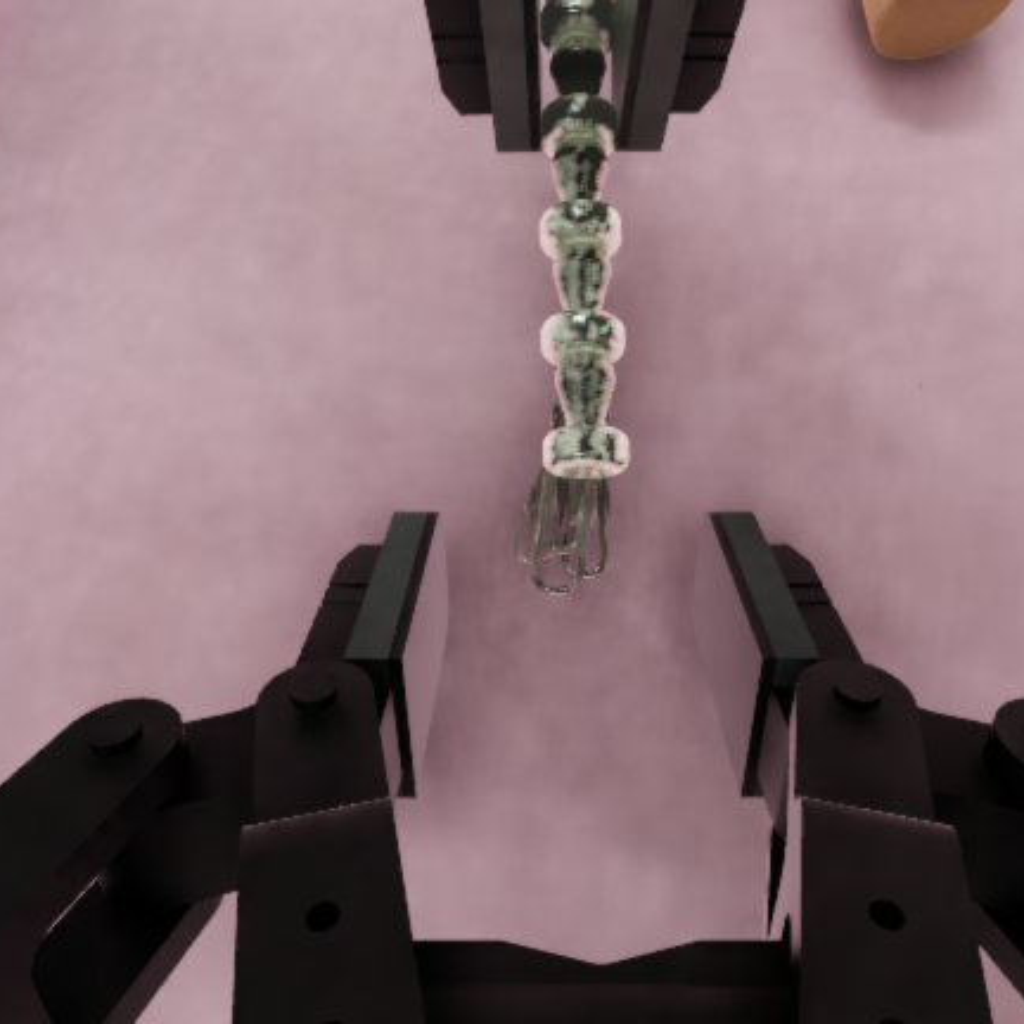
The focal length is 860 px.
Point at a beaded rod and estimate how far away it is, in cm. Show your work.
Pixel: (581, 235)
Edges: (540, 240), (620, 238)
Apparent size = √((620 − 540)² + (240 − 238)²) = 80 px
Real size ≈ 1.1 cm
Distance from the camera = focal length × real size / apparent size = 860 × 1.1 / 80 = 11.8 cm
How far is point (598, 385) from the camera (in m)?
0.11
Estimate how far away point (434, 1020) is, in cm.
6.1
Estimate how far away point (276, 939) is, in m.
0.06
